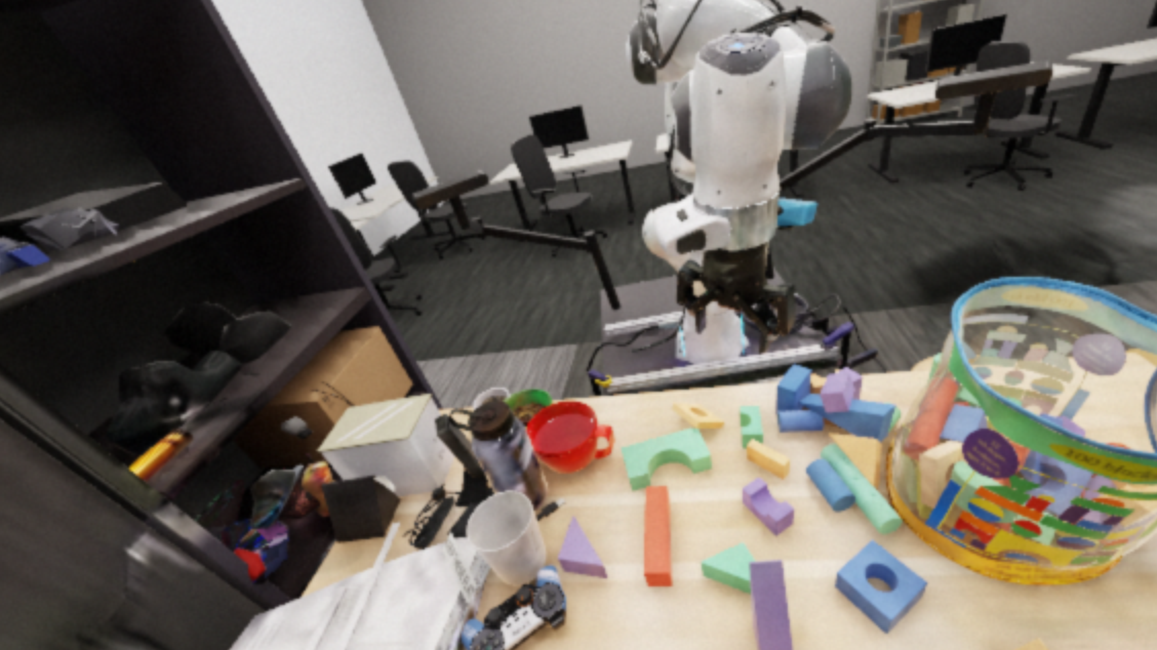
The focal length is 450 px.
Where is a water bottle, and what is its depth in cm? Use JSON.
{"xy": [499, 458], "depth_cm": 71.9}
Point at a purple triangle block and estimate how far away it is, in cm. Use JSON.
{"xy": [583, 558], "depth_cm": 67.9}
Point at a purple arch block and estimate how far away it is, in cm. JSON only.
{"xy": [760, 505], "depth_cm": 71.8}
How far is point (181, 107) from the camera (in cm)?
121.3
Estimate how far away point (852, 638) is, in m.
0.569
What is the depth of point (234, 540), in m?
1.052
